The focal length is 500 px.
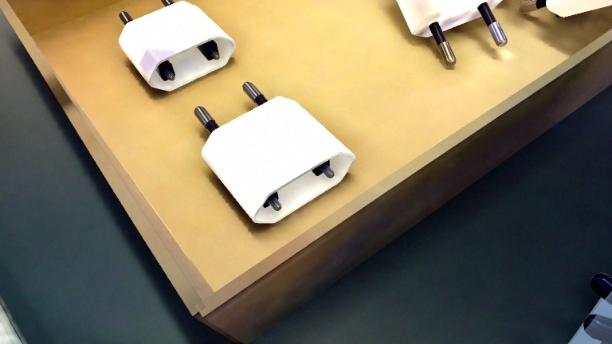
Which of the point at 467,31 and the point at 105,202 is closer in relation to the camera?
the point at 105,202

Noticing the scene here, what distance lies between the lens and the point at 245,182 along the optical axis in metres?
0.137

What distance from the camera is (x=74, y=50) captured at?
20.7 centimetres

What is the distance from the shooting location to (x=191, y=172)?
0.520 ft

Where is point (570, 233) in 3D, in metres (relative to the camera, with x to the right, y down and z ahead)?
(0.073, 0.017, 0.136)

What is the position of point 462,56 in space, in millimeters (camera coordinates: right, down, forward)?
(58, -43, 184)

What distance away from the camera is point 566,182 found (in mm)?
147

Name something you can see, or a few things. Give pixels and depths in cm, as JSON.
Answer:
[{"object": "white housing", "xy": [257, 166], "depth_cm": 13.7}]

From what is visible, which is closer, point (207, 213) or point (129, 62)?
point (207, 213)

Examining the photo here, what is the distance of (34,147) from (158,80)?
0.162 ft

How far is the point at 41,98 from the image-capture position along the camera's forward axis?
0.193 metres

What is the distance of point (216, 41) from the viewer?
0.194 metres

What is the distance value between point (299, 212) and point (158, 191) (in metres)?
0.046

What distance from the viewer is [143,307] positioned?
0.133 m

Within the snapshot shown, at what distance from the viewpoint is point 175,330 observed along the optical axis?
12.8 cm

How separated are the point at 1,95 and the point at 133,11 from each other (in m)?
0.066

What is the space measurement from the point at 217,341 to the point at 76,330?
3.8 centimetres

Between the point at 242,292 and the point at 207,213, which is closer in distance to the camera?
the point at 242,292
